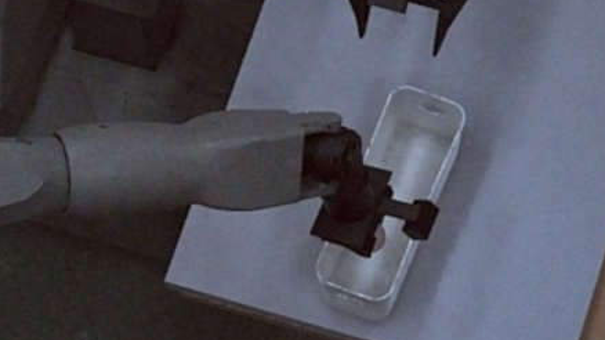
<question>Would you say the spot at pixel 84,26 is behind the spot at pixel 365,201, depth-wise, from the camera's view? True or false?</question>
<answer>true</answer>
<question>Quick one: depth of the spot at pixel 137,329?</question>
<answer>~15.2 ft</answer>
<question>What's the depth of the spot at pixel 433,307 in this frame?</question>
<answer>~13.1 ft</answer>
